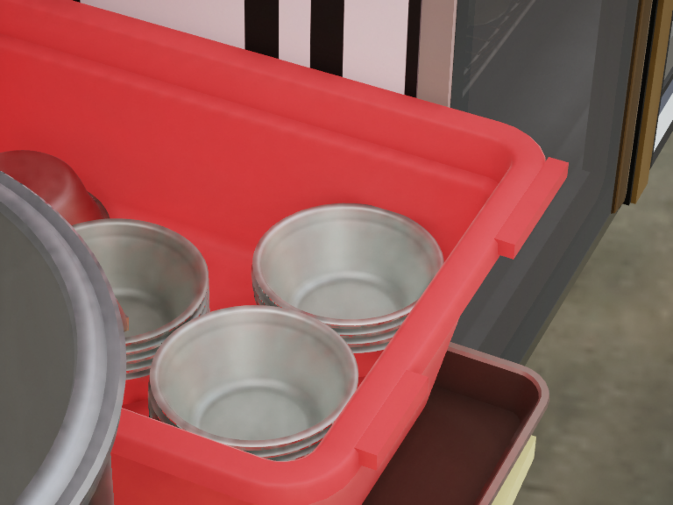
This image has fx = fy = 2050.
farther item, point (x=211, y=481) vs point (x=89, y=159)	point (x=89, y=159)
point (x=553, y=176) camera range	5.0 feet
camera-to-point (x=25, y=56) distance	5.6 feet
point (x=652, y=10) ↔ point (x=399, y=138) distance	2.2 feet
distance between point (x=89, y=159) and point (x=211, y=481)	1.7 feet
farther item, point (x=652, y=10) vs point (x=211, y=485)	point (x=652, y=10)
